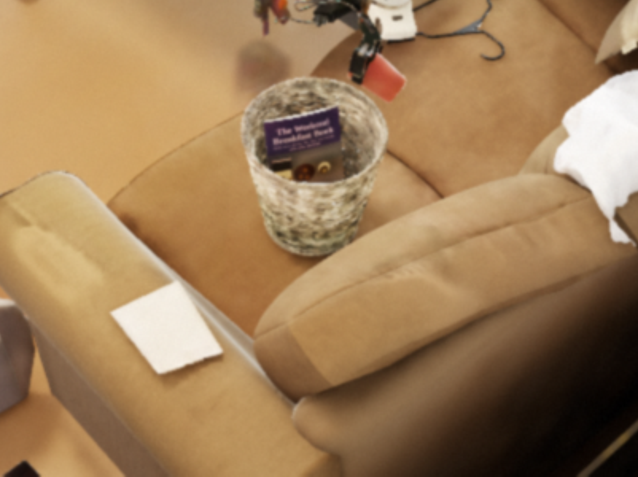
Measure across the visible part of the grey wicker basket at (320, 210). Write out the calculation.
True size ~ 26.6 cm
Edges: (253, 182), (386, 145)
Size in the image = sqrt((386 - 253)**2 + (182 - 145)**2) = 138 px
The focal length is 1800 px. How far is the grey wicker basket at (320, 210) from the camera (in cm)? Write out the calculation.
Depth = focal length * true size / size in the image = 1800 * 26.6 / 138 = 347.0 cm
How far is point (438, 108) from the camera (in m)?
3.85
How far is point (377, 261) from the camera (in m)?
3.02
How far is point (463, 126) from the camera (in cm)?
382.6
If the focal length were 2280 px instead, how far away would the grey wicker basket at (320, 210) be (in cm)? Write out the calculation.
Depth = focal length * true size / size in the image = 2280 * 26.6 / 138 = 439.5 cm
